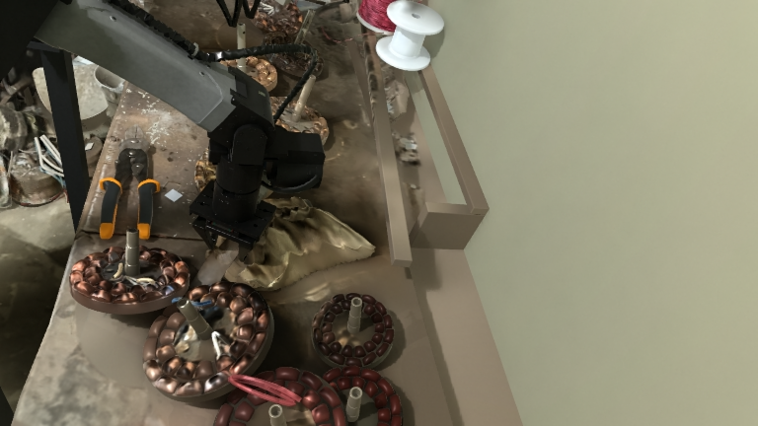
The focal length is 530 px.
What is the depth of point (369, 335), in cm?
74.5
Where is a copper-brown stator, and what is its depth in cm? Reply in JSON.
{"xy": [214, 317], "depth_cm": 67.3}
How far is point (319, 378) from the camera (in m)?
0.665
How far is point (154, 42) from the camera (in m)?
0.496
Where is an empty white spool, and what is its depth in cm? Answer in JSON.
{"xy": [425, 21], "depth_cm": 116.9}
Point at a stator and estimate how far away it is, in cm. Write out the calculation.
Position in the image: (335, 342)
Endpoints: (311, 329), (394, 331)
Apparent span = √((394 − 311)² + (331 − 329)²) = 83 px
Physical span ≈ 11.7 cm
Distance from the camera = focal length × physical span / apparent span = 530 × 11.7 / 83 = 74.7 cm
